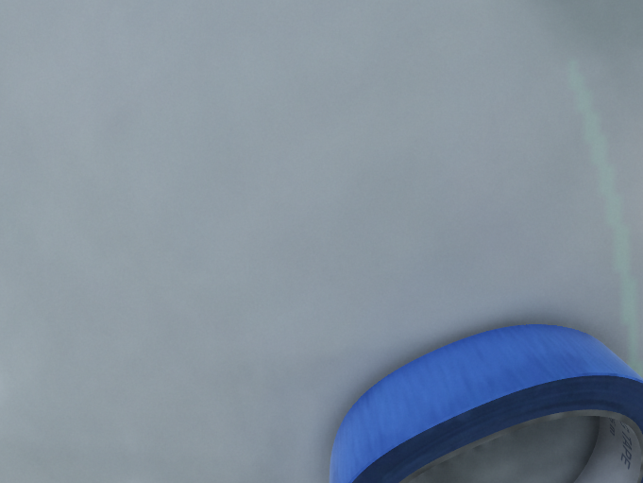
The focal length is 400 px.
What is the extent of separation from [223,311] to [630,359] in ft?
0.37

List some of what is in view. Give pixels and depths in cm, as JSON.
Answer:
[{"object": "blue masking tape", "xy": [432, 427], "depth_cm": 6.5}]

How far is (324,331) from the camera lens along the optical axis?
0.290 ft

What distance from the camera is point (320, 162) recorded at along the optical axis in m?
0.08

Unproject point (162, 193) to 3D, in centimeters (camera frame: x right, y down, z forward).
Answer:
(-3.4, -1.1, 8.3)

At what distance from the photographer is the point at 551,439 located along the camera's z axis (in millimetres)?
95

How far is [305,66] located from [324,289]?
0.05 m

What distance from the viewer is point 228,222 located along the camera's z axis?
0.08m

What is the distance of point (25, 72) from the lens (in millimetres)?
76

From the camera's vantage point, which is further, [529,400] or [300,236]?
[300,236]

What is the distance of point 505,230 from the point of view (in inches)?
3.21

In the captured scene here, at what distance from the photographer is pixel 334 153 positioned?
79mm

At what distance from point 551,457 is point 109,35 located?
165mm

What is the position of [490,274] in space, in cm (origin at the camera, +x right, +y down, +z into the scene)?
(3.8, 0.7, 8.4)

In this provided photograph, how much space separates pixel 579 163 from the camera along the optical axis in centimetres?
7.7

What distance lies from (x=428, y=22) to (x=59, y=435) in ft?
0.51

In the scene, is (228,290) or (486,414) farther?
(228,290)

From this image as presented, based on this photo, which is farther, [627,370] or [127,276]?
[127,276]
